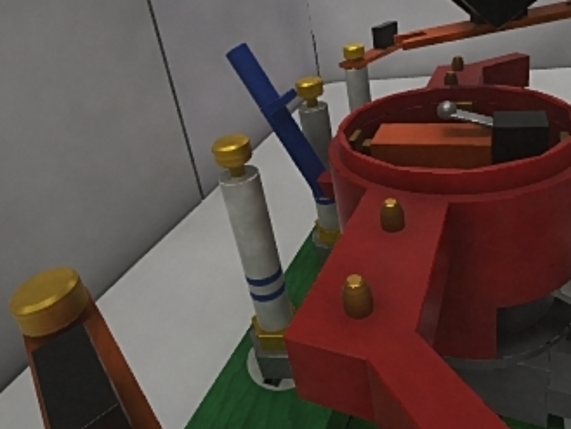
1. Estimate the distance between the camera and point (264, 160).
I'd say 49.8 cm.
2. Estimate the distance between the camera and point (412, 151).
I'd say 13.3 cm.
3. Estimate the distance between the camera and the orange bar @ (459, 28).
I'd say 13.9 cm.
